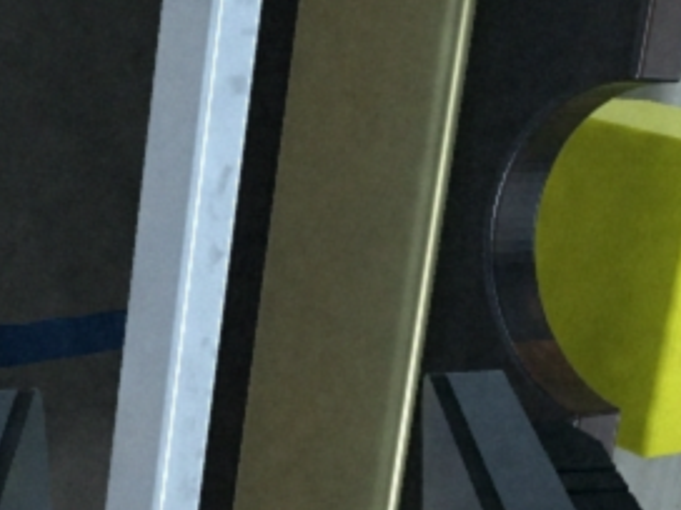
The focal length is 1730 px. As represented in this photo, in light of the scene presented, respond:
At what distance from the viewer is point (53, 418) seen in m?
0.399

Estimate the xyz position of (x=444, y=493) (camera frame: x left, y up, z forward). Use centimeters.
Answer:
(-0.9, -2.0, 14.6)

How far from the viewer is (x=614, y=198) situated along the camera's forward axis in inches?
10.66

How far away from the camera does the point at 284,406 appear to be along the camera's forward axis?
0.821ft

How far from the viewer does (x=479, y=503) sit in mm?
127

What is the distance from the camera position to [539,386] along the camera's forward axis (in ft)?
0.719

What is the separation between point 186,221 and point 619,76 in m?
0.055

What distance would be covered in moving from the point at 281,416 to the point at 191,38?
0.209 feet

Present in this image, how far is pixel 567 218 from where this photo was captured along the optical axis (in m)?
0.278

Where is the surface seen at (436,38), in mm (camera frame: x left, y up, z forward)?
(-12, 28, 225)

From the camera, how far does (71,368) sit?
0.399m

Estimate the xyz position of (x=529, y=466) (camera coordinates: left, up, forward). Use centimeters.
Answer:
(-1.4, -1.6, 13.3)

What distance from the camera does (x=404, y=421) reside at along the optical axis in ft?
0.770

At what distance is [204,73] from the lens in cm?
21.1

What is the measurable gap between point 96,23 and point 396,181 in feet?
0.547
